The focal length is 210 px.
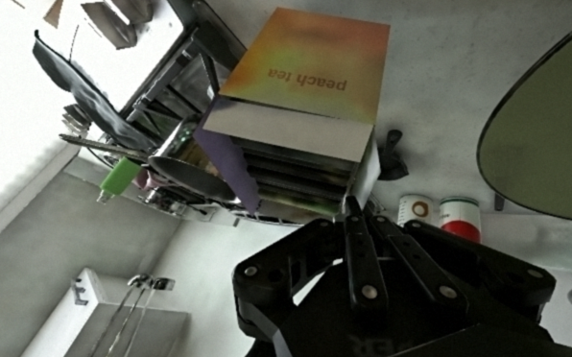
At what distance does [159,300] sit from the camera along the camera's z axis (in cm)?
117.3

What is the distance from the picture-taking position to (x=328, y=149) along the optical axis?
0.324ft

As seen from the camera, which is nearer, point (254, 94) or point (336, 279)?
point (336, 279)

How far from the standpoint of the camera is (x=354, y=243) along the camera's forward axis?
0.091 meters

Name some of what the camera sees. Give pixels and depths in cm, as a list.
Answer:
- dark packet [306, 197]: 19.4 cm
- orange box [278, 66]: 13.4 cm

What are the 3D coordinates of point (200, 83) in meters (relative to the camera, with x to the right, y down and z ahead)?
(-0.160, -0.187, 0.454)

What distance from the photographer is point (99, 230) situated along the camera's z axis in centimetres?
141.5

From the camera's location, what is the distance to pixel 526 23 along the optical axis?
0.519 feet

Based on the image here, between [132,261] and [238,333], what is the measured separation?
105.9 cm

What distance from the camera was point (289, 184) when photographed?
171mm

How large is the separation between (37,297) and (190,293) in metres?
0.767

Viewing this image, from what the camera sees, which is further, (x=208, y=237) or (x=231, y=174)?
(x=208, y=237)

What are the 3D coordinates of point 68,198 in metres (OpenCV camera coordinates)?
(-1.131, 0.105, 1.348)

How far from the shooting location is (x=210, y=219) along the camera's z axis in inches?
52.40

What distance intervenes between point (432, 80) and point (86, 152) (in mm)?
1455

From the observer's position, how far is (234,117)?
0.117 metres

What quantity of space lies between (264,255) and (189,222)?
1.618 metres

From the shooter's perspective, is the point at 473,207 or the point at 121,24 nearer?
the point at 121,24
